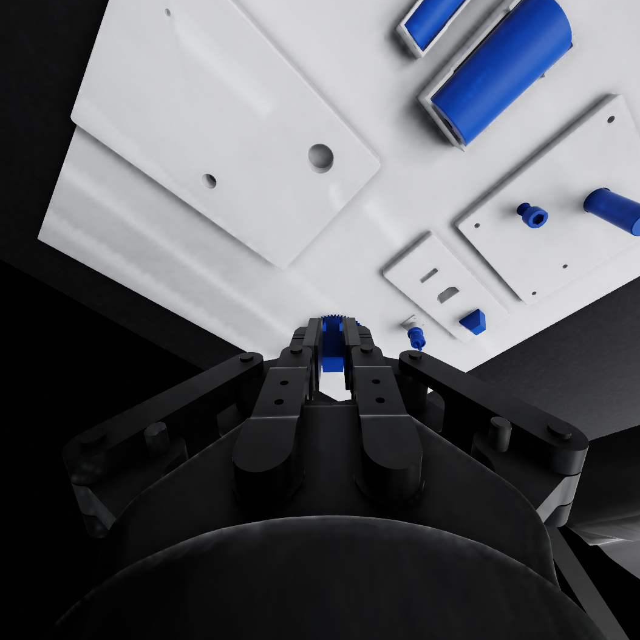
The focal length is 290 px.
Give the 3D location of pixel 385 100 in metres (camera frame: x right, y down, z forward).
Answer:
(0.040, -0.132, 0.161)

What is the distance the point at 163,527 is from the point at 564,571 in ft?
0.63

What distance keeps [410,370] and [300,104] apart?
15.4 cm

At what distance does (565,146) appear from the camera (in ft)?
0.53

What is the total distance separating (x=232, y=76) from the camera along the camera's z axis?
5.87 inches

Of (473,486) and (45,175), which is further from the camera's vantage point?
(45,175)

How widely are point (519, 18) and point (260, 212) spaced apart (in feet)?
0.55

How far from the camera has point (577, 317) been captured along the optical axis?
0.27m

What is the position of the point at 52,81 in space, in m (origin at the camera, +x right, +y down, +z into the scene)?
(-0.156, -0.142, 0.173)

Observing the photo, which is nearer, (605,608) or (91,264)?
(605,608)

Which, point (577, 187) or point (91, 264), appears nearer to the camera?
point (577, 187)

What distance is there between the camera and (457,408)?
0.09 m

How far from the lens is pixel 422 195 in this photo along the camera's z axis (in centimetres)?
19.6

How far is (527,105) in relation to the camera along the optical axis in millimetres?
157

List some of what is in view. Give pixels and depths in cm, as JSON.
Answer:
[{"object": "thin blue cylinder", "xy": [438, 11], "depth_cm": 12.5}, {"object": "thick blue cylinder", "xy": [468, 91], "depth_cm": 13.2}]

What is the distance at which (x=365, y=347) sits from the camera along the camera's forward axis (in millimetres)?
117

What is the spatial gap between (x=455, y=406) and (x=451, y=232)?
16.5cm

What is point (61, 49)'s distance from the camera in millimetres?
163
